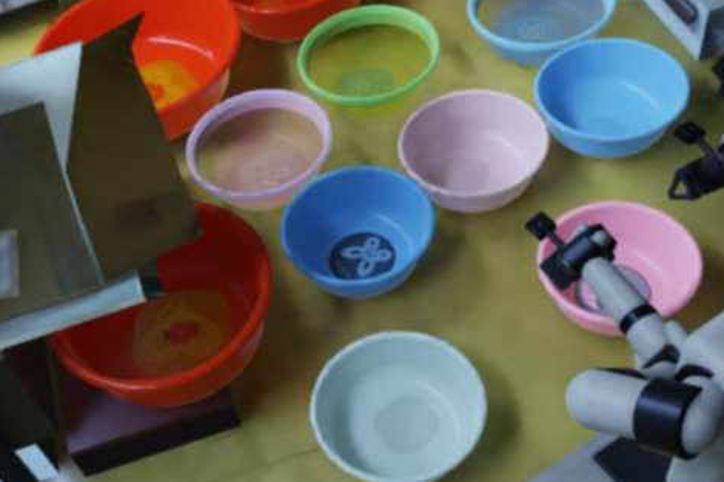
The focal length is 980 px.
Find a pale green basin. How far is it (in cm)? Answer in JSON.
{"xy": [388, 424], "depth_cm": 204.8}
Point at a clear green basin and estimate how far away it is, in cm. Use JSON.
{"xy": [359, 50], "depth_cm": 273.0}
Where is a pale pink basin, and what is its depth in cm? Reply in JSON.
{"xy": [453, 130], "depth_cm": 246.8}
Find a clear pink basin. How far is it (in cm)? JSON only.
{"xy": [248, 147], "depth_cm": 261.2}
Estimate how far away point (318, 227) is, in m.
2.377
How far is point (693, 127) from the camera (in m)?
1.912
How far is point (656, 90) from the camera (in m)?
2.405
